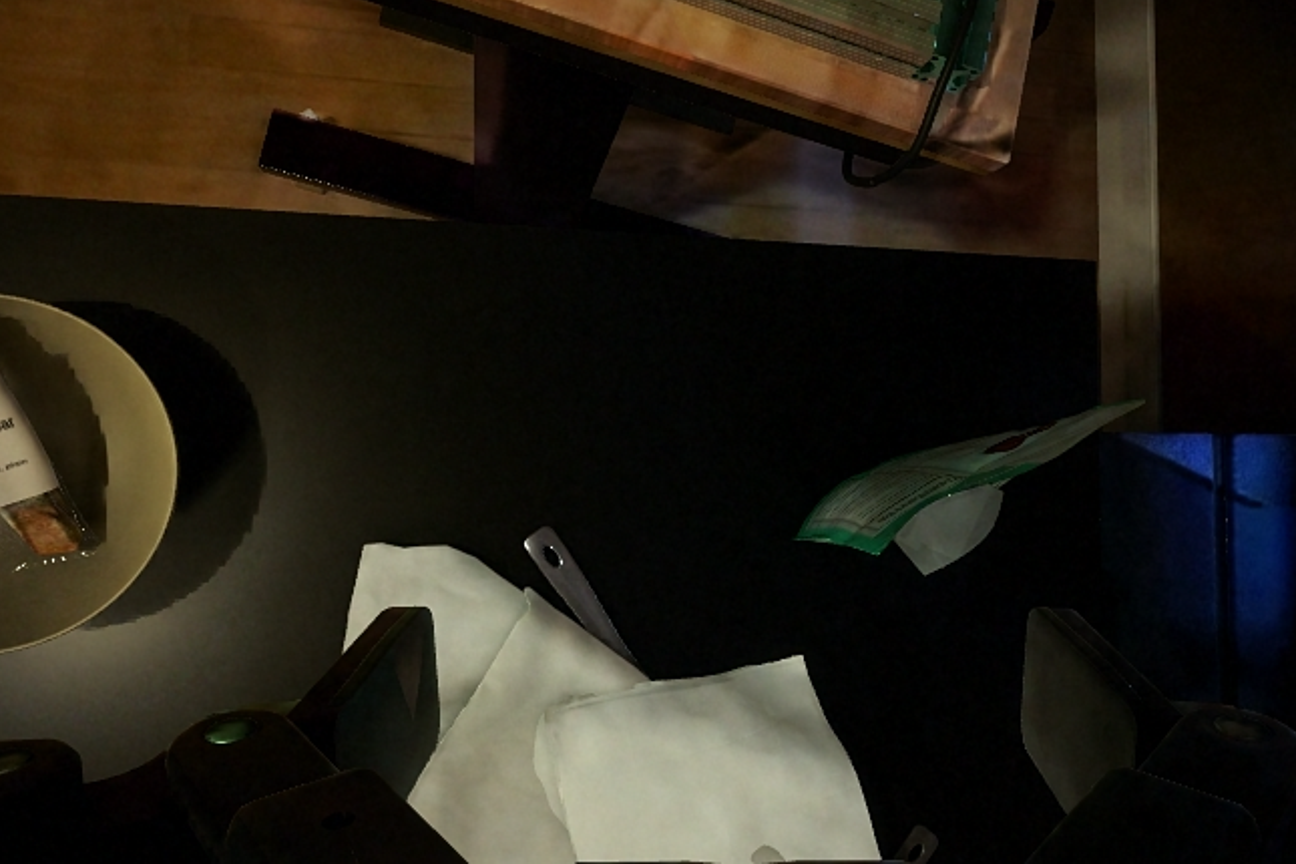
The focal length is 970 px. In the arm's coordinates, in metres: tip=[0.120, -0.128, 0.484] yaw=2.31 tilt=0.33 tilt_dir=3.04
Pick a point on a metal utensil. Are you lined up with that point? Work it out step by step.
Metal utensil: at (569, 589)
Where the gripper would land: (540, 517)
Gap right in the image ≈ 0.016 m
Gap up in the image ≈ -0.042 m
Image right, in the arm's axes = (cos(yaw), sin(yaw)) = (cos(2.31), sin(2.31)) = (-0.674, 0.739)
Image up, in the arm's axes = (-sin(yaw), cos(yaw)) = (-0.739, -0.674)
Move = gap right × image right + gap up × image up = 0.016 × (-0.674, 0.739) + (-0.042) × (-0.739, -0.674) = (0.020, 0.040) m
Target = tip + move = (0.120, -0.128) + (0.020, 0.040) = (0.140, -0.088) m
Length of the move = √(0.020² + 0.040²) = 0.045 m
Lined up (within 0.02 m)? 0.045 ≥ 0.02, so no
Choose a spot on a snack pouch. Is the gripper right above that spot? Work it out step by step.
Snack pouch: at (923, 487)
Where the gripper would land: (540, 517)
Gap right in the image ≈ 0.178 m
Gap up in the image ≈ 0.019 m
Image right, in the arm's axes = (cos(yaw), sin(yaw)) = (cos(2.31), sin(2.31)) = (-0.674, 0.739)
Image up, in the arm's axes = (-sin(yaw), cos(yaw)) = (-0.739, -0.674)
Move = gap right × image right + gap up × image up = 0.178 × (-0.674, 0.739) + 0.019 × (-0.739, -0.674) = (-0.134, 0.119) m
Target = tip + move = (0.120, -0.128) + (-0.134, 0.119) = (-0.014, -0.009) m
Length of the move = √((-0.134)² + 0.119²) = 0.179 m
Lined up (within 0.02 m)? 0.179 ≥ 0.02, so no
